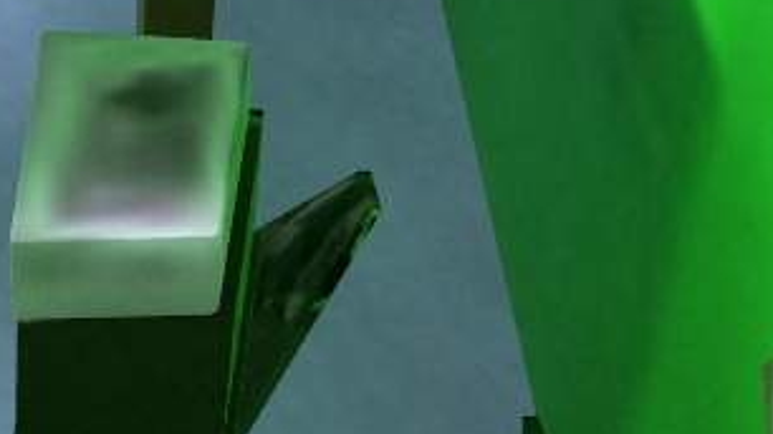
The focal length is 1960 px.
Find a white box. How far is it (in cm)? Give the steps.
Pixel: (135, 223)
Opposite edges: (20, 172), (236, 189)
Apparent span = √((236 − 20)² + (189 − 172)²) = 217 px
Physical span ≈ 9.6 cm
Depth = focal length × physical span ÷ apparent span = 1960 × 9.6 ÷ 217 = 86.7 cm
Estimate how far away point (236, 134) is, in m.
0.89
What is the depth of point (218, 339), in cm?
84.1
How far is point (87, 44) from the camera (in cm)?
95.9
